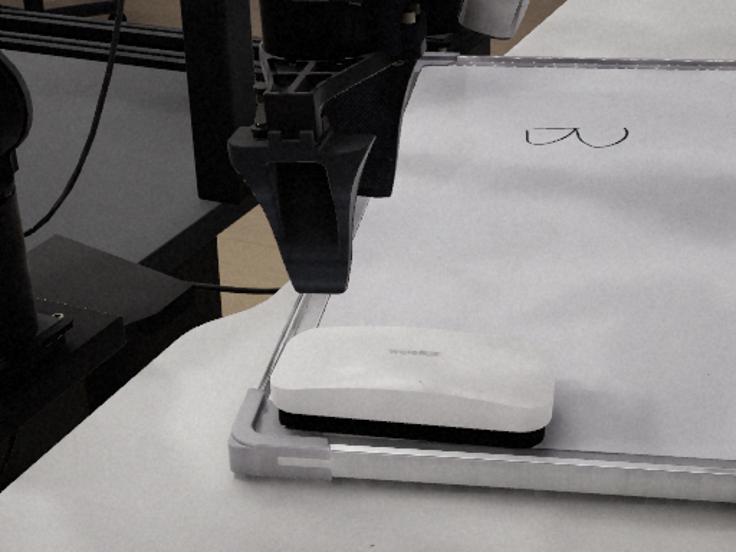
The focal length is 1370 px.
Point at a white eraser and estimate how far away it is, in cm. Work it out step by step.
Pixel: (368, 361)
Endpoints: (273, 371), (553, 395)
Span in the image = √((553 − 273)² + (395 − 371)²) = 281 px
Actual span ≈ 12.9 cm
Distance = focal length × actual span ÷ span in the image = 1370 × 12.9 ÷ 281 = 62.9 cm
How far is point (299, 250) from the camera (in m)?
0.560
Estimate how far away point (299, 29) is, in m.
0.550
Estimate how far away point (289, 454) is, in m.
0.613
